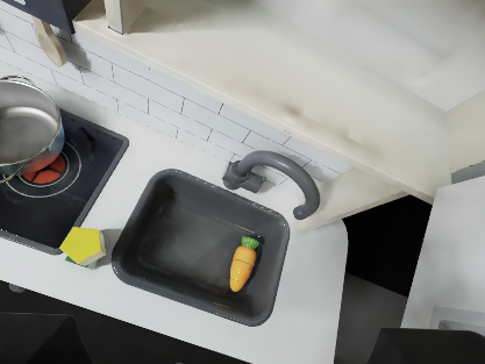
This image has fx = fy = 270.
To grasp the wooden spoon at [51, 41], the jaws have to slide left.
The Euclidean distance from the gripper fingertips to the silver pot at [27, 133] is 413 millimeters.
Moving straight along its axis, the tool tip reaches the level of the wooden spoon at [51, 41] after 214 millimeters.
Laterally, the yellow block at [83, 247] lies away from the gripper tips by 166 millimeters left.
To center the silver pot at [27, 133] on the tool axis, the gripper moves 299 millimeters left and 104 millimeters up.
